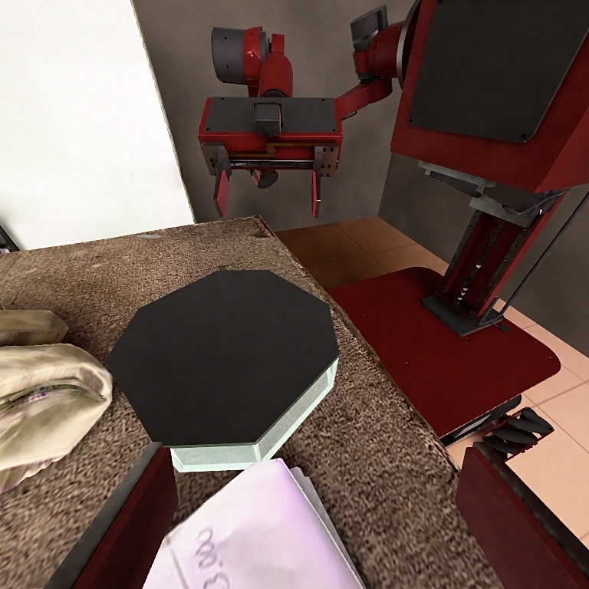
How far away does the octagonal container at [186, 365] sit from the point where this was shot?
About 153 millimeters.
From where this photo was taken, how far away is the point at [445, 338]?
About 742 millimeters.
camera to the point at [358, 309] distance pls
About 838 millimeters.
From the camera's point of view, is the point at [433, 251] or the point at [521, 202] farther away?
The point at [433, 251].
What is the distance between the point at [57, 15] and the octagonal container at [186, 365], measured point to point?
About 1168 millimeters.
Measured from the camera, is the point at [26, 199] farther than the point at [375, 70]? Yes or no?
Yes.
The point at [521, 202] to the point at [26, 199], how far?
About 1420 millimeters.
